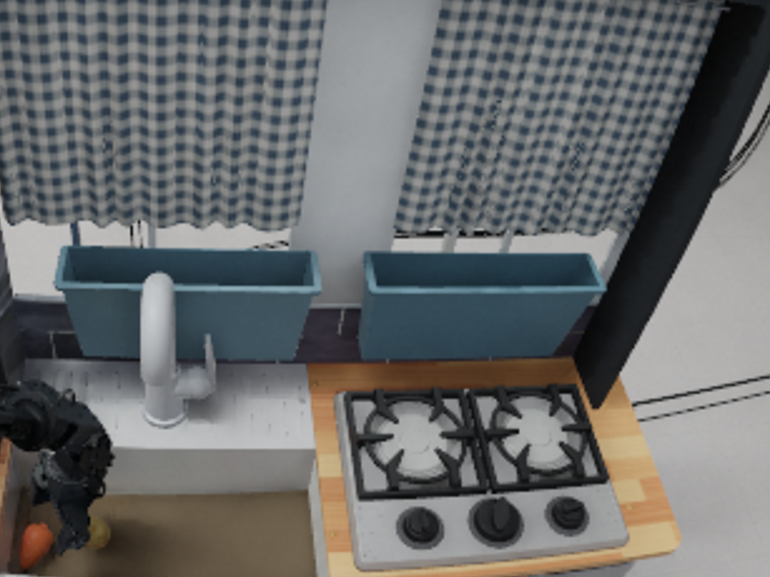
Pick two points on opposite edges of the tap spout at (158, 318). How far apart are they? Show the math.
Physical span ≈ 9.7 cm
Opposite edges: (158, 273), (158, 386)
Span in pixels = 386 - 273 = 113 px
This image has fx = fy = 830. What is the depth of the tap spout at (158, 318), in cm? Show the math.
Depth = focal length · physical span / span in pixels = 830 · 9.7 / 113 = 71.2 cm
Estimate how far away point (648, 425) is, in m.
1.552
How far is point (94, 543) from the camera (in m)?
0.804
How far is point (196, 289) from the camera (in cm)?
76.3
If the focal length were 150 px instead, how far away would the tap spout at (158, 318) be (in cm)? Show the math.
Depth = focal length · physical span / span in pixels = 150 · 9.7 / 113 = 12.9 cm
